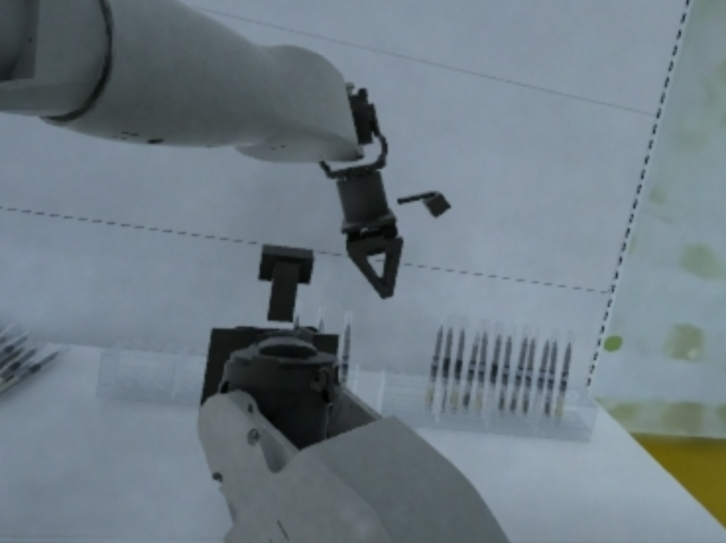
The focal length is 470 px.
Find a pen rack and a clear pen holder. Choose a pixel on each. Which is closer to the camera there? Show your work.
Pen rack: at (113, 370), depth: about 58.2 cm
Clear pen holder: at (526, 429), depth: about 66.1 cm
Compare the depths: 58.2 < 66.1
Closer to the camera: pen rack
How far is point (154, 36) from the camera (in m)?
0.28
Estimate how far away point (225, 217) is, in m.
0.67
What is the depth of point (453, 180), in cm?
72.3
